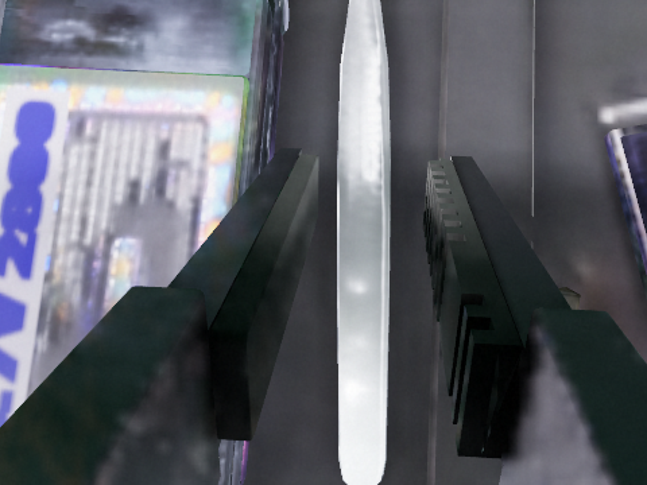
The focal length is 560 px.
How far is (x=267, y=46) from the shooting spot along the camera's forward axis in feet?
0.404

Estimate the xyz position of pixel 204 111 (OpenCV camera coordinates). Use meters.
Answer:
(-0.024, -0.027, 0.116)

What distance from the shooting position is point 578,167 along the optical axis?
0.430 feet

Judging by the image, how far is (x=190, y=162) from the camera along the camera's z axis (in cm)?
11.5

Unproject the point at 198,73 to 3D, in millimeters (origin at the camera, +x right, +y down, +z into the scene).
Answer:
(-26, -35, 118)

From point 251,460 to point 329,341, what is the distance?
0.031m

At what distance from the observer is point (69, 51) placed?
122 millimetres

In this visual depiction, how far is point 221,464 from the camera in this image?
0.351ft

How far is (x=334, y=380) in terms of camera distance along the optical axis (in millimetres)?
128

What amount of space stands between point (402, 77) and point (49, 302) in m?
0.093

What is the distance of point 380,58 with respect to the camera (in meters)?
0.128

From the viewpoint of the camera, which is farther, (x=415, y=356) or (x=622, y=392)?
(x=415, y=356)

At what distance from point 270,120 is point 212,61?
1.7 centimetres

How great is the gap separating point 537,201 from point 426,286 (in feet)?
0.109

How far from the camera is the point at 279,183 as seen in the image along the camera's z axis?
0.079 m

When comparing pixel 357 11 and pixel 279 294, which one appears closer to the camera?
pixel 279 294
